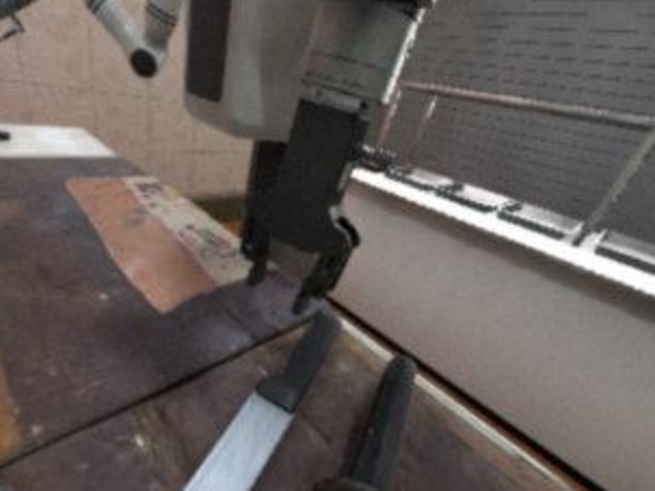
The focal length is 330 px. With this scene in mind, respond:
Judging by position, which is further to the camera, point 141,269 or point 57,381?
point 141,269

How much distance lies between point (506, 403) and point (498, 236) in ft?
2.349

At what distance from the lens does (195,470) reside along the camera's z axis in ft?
0.572

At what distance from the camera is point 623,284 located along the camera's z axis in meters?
1.230

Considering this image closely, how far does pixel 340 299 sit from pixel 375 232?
466 millimetres

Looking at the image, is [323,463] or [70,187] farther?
[70,187]

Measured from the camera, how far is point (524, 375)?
58.10 inches

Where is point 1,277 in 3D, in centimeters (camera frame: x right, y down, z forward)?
(-30.9, 3.0, 25.0)

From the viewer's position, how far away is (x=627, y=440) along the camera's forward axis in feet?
4.335

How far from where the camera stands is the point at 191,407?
20.6 cm

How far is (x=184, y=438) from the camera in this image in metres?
0.188

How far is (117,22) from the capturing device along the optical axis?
0.653 meters

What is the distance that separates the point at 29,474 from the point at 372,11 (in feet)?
0.980

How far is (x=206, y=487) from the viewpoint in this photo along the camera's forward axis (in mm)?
163

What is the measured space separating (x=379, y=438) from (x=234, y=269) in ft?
0.800

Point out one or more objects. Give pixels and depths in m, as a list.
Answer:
- printed cloth (163, 239): 0.391 m
- silver bladed knife (249, 440): 0.195 m

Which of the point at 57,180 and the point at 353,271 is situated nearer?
the point at 57,180

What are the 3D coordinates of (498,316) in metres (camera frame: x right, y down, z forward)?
(0.654, 0.305, 1.499)
